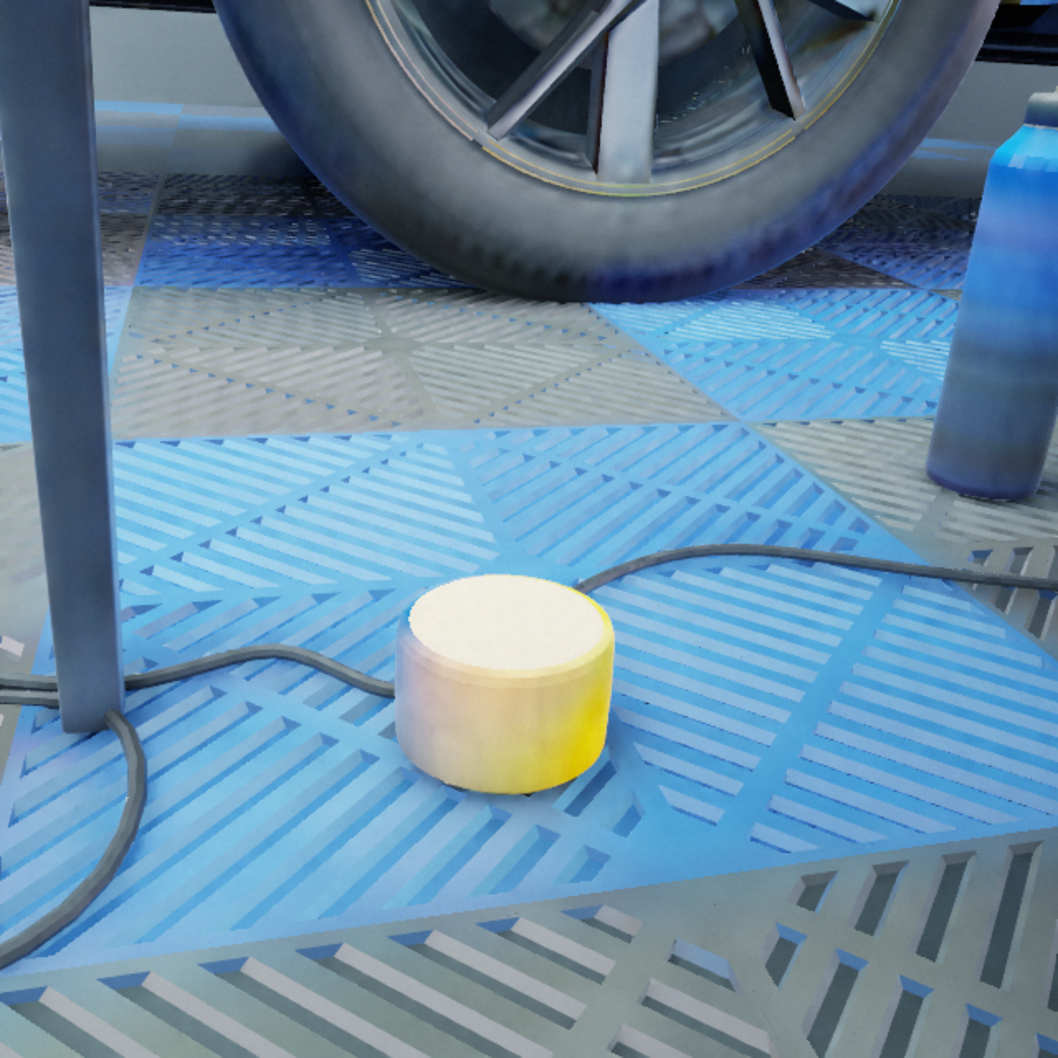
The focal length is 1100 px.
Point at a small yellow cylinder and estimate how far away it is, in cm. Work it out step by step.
Pixel: (514, 746)
Edges: (395, 721), (606, 732)
Size in pixels = √((606 - 395)² + (732 - 721)²) = 211 px
Actual size ≈ 7.0 cm
Distance from the camera = focal length · actual size / size in pixels = 1100 · 7.0 / 211 = 36.5 cm
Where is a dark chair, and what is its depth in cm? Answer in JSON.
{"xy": [50, 172], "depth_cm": 29.4}
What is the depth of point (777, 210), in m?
1.003
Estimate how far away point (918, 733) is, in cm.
40.3
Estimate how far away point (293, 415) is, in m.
0.680
